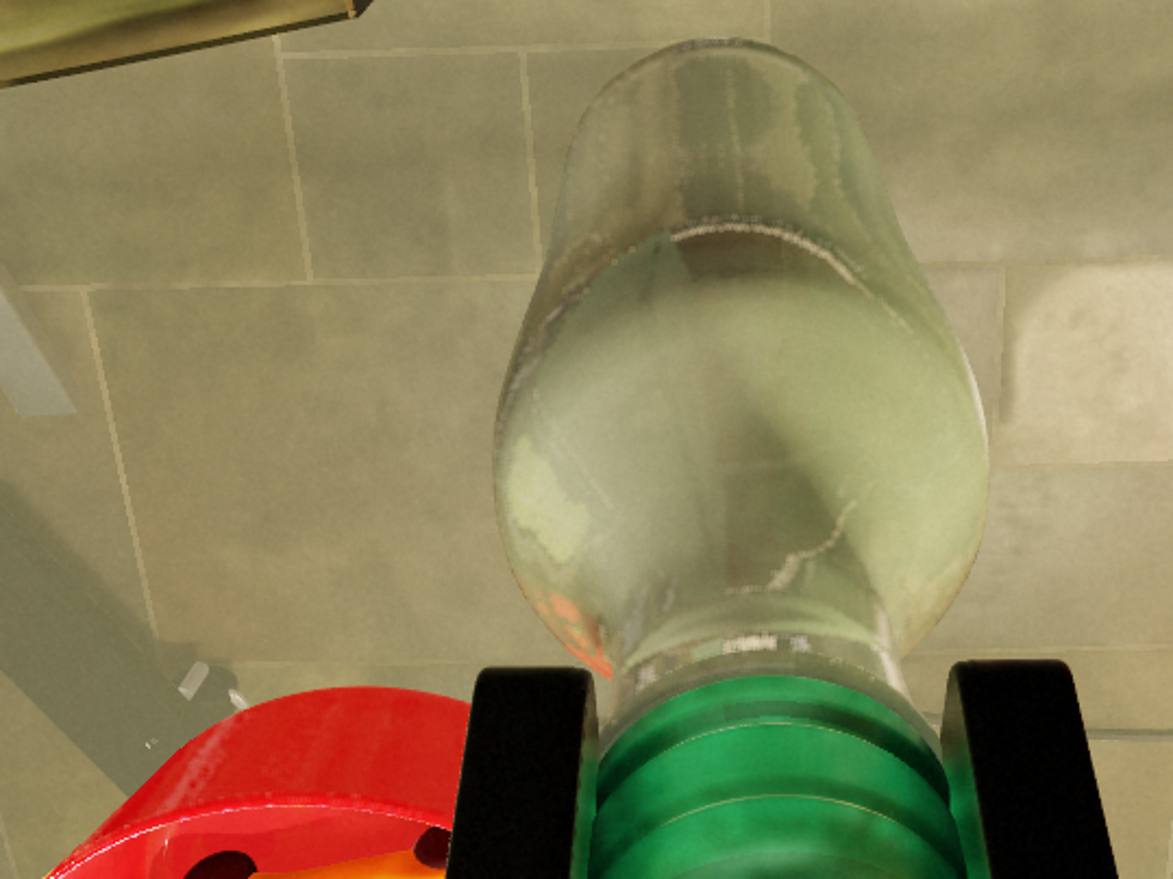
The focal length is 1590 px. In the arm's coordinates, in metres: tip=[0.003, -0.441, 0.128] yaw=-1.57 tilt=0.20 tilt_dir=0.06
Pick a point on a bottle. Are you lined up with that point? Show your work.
Bottle: at (675, 392)
Where the gripper would land: (739, 151)
Error right in the picture ≈ -0.007 m
Error up in the picture ≈ 0.012 m (measured in the arm's xy plane; from this camera angle, the point appears below the landing spot)
Picture right, in the arm's axes = (cos(yaw), sin(yaw)) = (cos(-1.57), sin(-1.57)) = (0.001, -1.000)
Picture up, in the arm's axes = (-sin(yaw), cos(yaw)) = (1.000, 0.001)
Move = error right * picture right + error up * picture up = -0.007 * (0.001, -1.000) + 0.012 * (1.000, 0.001) = (0.012, 0.007) m
Goal = tip + move = (0.003, -0.441) + (0.012, 0.007) = (0.015, -0.434) m
Distance to move = sqrt(0.012^2 + 0.007^2) = 0.014 m
Lined up (within 0.02 m)? 0.014 < 0.02, so yes
